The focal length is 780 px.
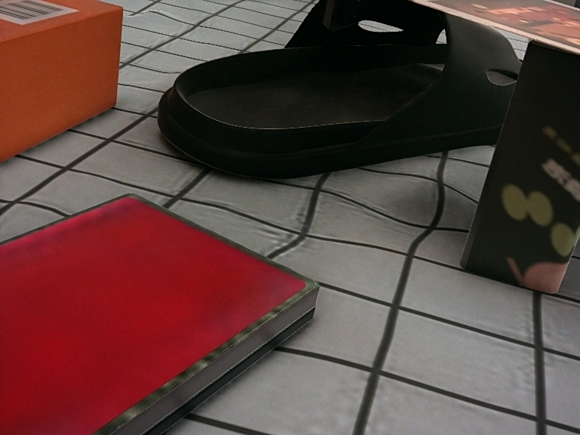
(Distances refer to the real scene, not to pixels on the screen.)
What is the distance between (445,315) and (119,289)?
0.107 m

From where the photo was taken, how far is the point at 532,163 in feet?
0.856

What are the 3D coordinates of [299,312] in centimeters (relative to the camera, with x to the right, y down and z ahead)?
(0.3, 2.8, 22.9)

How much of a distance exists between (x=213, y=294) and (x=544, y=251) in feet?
0.403

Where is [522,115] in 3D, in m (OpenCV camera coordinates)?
(0.077, -0.033, 0.256)

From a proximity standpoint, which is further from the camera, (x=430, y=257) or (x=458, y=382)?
(x=430, y=257)

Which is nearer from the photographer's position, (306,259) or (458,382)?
(458,382)

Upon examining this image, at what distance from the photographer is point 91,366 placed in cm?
18.4

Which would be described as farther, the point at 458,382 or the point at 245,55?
the point at 245,55

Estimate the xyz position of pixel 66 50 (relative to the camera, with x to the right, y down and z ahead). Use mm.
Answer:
(-92, -69, 320)

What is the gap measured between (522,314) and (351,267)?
6.0 cm

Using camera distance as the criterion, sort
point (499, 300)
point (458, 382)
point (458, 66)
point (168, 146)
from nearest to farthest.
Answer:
1. point (458, 382)
2. point (499, 300)
3. point (168, 146)
4. point (458, 66)

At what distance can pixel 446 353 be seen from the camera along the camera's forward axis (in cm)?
23.6

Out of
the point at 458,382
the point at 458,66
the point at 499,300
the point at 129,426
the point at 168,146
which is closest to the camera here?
the point at 129,426

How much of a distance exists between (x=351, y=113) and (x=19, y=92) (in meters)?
0.161

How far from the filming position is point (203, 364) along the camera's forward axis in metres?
0.192

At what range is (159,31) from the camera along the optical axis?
0.519 meters

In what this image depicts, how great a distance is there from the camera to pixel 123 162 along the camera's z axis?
1.055ft

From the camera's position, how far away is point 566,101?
0.819 feet

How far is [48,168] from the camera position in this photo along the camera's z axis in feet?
0.998

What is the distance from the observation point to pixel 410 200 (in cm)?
33.2

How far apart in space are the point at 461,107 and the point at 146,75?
0.173 metres

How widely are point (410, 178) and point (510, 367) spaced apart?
0.130 m
